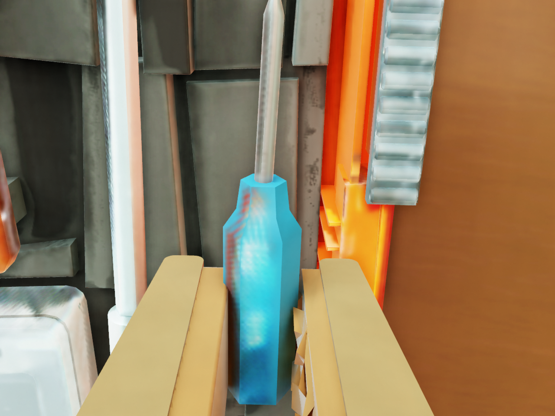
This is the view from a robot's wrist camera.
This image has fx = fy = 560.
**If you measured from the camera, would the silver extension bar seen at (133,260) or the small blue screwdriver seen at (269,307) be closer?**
small blue screwdriver

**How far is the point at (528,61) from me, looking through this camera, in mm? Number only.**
91

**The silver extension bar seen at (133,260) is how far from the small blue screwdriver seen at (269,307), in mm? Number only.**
28

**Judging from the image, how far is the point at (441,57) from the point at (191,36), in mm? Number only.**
40

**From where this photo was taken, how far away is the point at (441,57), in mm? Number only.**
91

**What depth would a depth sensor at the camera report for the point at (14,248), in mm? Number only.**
82

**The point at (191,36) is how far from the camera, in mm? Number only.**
80

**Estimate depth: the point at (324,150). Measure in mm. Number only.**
93

